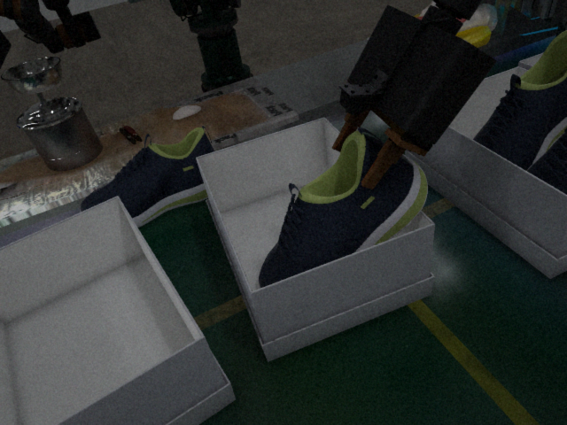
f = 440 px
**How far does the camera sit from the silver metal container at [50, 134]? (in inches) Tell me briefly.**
Roughly 33.3 inches.

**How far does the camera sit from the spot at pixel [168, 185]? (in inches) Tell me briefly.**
Roughly 30.2 inches.

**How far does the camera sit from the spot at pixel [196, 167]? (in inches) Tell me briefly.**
Roughly 30.1 inches.

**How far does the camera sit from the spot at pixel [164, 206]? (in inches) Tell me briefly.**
Roughly 30.7 inches.

